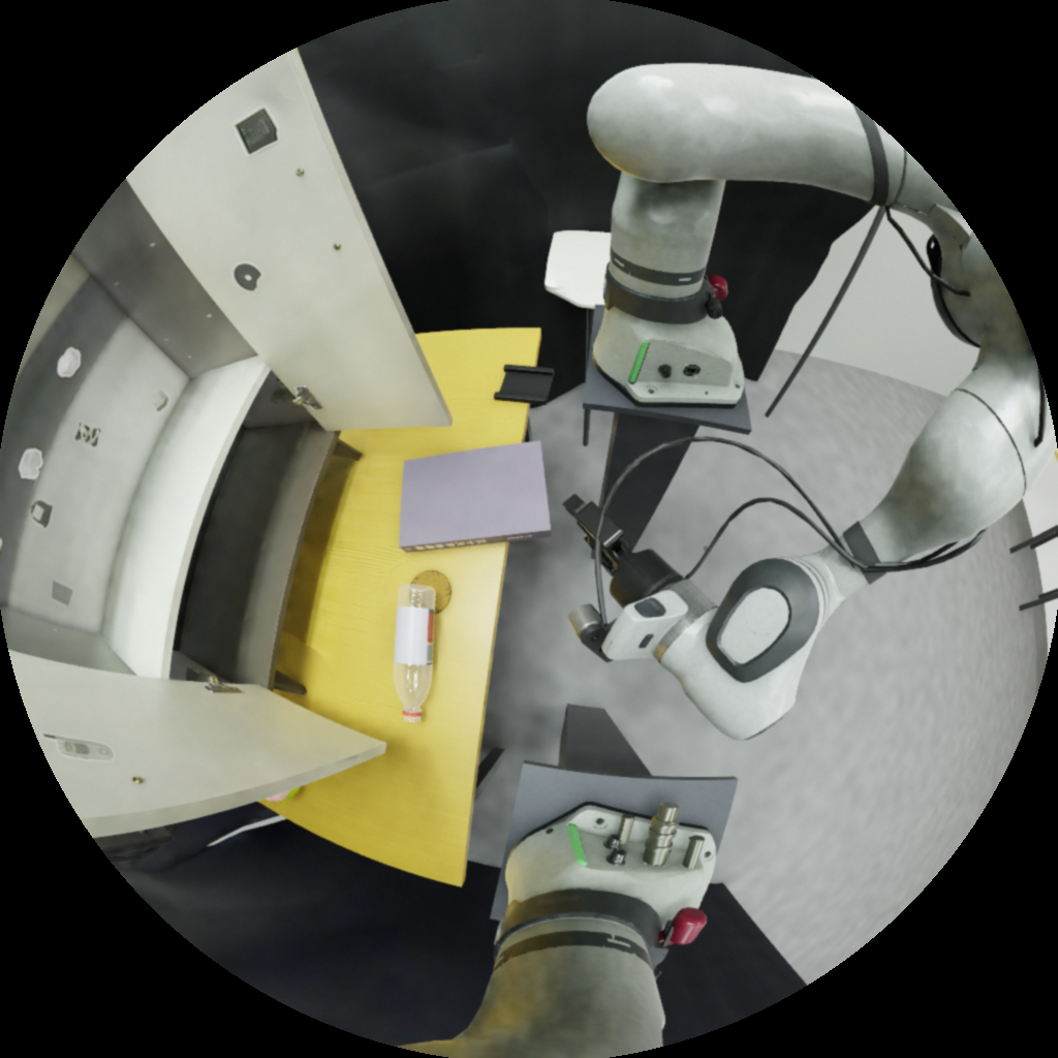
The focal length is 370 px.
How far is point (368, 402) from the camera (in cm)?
50.9
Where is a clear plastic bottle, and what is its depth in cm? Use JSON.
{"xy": [415, 608], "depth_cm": 53.7}
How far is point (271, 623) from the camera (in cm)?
48.1
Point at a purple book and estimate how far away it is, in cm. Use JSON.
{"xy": [441, 498], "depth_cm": 62.8}
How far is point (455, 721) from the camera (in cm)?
53.2
